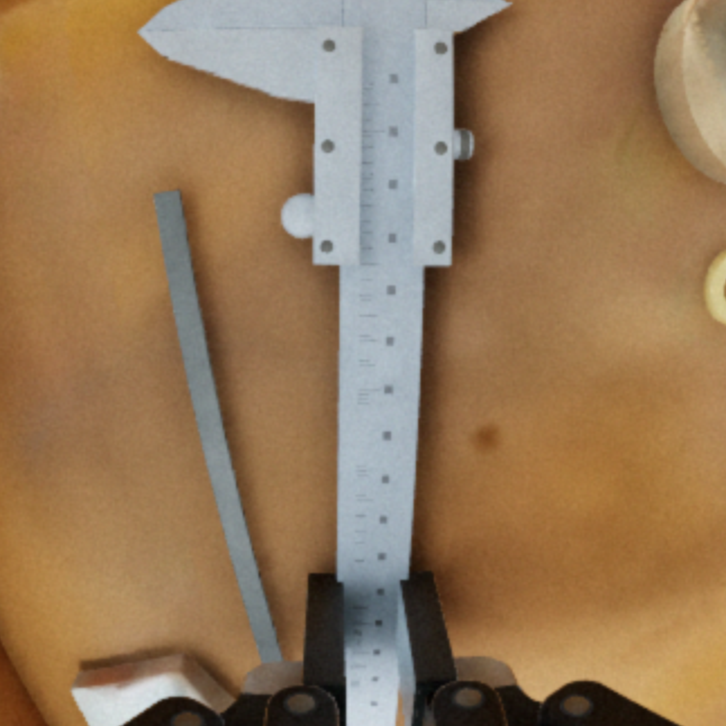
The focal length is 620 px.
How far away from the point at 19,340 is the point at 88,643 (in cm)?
8.6

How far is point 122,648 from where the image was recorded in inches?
5.81

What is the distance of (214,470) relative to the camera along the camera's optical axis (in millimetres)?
130

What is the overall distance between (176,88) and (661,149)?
103 millimetres

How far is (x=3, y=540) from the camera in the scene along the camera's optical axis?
13.8cm

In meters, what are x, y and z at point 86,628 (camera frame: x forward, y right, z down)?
(0.146, -0.071, 0.075)

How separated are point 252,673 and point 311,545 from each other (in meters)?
0.04

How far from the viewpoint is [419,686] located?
0.10 meters

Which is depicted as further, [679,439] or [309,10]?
[679,439]

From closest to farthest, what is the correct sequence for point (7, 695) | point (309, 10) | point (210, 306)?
point (309, 10), point (210, 306), point (7, 695)

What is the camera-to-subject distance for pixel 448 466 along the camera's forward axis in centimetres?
13.4

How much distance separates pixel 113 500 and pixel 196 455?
0.03m

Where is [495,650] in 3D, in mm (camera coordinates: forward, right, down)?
(150, 34, 77)

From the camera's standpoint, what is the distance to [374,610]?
0.14 metres

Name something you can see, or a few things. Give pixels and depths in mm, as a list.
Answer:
- silver vernier caliper (378, 219): 113 mm
- dark grey thin strip (174, 248): 116 mm

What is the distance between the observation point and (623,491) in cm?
13.9

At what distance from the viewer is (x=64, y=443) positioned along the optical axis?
130mm

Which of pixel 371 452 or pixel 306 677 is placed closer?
pixel 306 677
